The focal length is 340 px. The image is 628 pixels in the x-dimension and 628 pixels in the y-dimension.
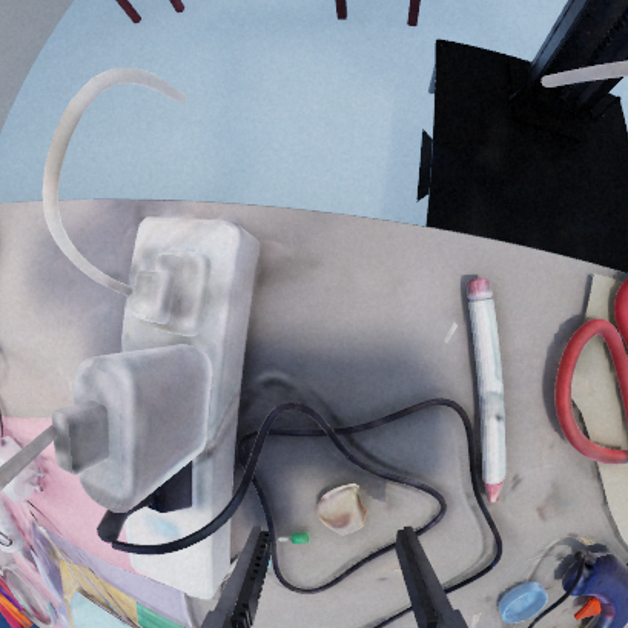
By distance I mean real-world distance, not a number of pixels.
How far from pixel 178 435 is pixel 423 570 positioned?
96 mm

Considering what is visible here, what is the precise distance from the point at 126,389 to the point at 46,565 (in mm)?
323

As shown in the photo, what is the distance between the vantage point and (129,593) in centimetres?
17.3

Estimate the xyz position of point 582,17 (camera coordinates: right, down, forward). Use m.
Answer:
(0.375, -0.419, 0.235)

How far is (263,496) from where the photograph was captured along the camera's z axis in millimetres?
158

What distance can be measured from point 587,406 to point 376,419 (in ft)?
0.377

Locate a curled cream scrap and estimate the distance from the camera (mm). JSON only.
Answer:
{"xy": [335, 510], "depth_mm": 145}

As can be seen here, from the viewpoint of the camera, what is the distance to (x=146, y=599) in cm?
17.1

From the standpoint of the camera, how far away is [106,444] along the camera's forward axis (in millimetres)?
75

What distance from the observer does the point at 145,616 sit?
16.8 cm

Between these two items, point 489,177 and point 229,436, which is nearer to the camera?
point 229,436

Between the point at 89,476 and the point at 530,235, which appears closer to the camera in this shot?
the point at 89,476

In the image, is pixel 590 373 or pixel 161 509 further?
pixel 590 373

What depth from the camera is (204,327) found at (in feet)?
0.434

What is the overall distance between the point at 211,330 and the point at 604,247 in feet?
2.348

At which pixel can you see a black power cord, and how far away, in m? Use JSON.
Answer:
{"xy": [257, 447], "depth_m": 0.112}

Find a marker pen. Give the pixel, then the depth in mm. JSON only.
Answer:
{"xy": [493, 387], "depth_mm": 135}

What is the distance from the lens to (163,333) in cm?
13.5

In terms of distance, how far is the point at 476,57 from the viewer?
52.6 centimetres

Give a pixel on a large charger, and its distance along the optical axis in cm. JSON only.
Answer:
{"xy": [160, 412], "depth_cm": 9.2}

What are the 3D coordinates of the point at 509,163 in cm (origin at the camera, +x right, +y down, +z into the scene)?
(36.2, -28.0, 51.8)
